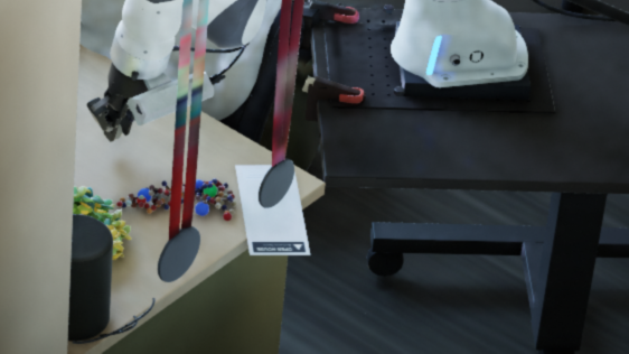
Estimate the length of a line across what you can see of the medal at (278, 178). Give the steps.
True size ≈ 7.7 cm
Edge pixels: (264, 207), (288, 159)
Apparent size = √((288 - 264)² + (207 - 159)²) = 54 px
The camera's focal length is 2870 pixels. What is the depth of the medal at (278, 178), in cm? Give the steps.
Depth = focal length × true size / apparent size = 2870 × 7.7 / 54 = 409.2 cm
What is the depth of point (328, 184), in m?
4.475
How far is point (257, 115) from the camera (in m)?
4.574
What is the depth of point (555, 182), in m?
4.494
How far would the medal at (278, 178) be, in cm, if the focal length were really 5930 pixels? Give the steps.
Depth = focal length × true size / apparent size = 5930 × 7.7 / 54 = 845.6 cm
